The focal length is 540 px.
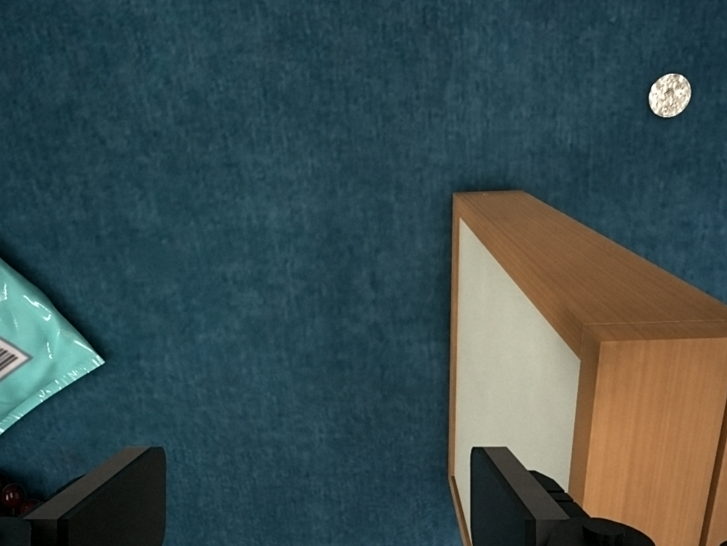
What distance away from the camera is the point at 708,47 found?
332 millimetres

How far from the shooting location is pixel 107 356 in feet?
1.30

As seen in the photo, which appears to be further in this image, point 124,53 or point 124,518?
point 124,53

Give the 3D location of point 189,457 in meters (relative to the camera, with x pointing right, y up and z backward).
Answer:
(-0.135, -0.144, -0.422)

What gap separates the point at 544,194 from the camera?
36.0 centimetres

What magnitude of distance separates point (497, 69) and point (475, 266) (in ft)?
0.42

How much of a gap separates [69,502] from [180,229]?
30.2cm

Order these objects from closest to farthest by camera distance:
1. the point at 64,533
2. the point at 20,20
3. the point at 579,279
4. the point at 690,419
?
1. the point at 64,533
2. the point at 690,419
3. the point at 579,279
4. the point at 20,20

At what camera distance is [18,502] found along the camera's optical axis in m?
0.41

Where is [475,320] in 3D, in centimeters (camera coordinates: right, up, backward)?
(6.5, -2.8, -31.1)

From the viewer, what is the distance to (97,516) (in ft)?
0.28

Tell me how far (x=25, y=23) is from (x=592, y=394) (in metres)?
0.37

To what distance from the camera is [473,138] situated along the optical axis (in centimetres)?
34.9

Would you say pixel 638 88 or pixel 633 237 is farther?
pixel 633 237

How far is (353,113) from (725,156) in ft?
0.80

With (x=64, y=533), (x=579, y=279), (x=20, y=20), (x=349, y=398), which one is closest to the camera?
(x=64, y=533)

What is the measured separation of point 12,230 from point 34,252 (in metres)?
0.02

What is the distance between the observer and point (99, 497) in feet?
0.28

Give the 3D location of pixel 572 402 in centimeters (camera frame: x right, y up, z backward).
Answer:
(6.4, -4.0, -16.6)

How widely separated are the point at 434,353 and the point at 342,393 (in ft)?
0.25

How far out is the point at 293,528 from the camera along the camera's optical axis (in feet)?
1.45

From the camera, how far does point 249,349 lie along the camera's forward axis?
0.39 meters
